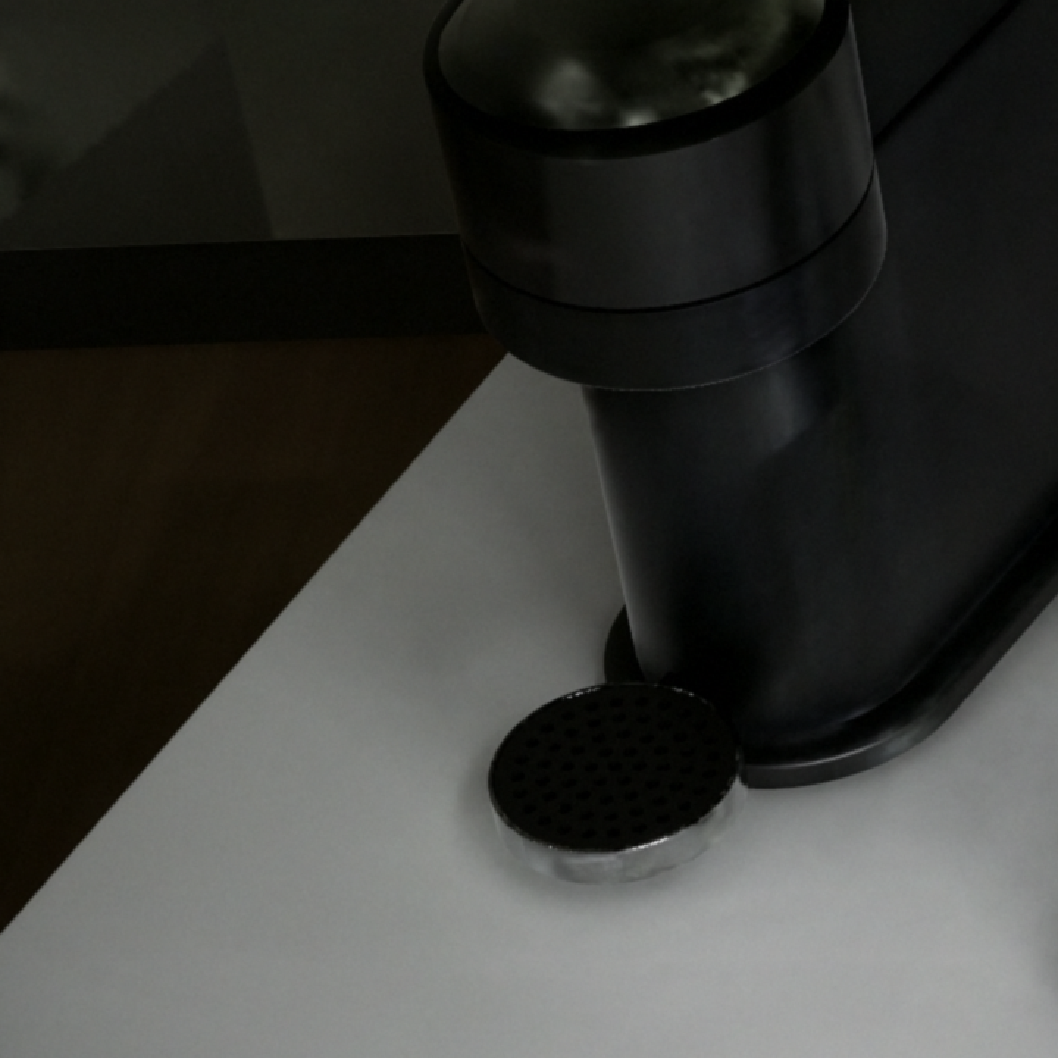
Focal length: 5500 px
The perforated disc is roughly 0.09m across.
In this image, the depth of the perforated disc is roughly 1.91m.
